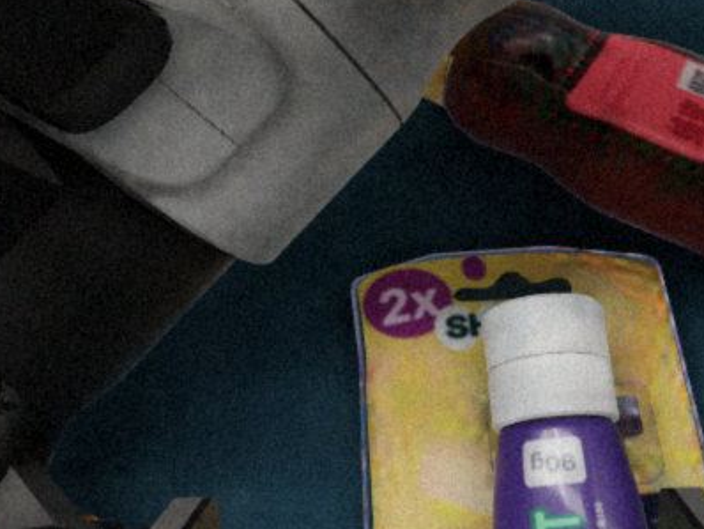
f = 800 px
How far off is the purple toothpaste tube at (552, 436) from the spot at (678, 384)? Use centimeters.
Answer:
6.3 cm
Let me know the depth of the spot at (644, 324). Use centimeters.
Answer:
23.9 cm
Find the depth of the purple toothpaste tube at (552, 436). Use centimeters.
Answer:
18.9 cm
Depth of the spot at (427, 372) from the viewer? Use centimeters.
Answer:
24.1 cm
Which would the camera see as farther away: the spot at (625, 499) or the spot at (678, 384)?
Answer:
the spot at (678, 384)
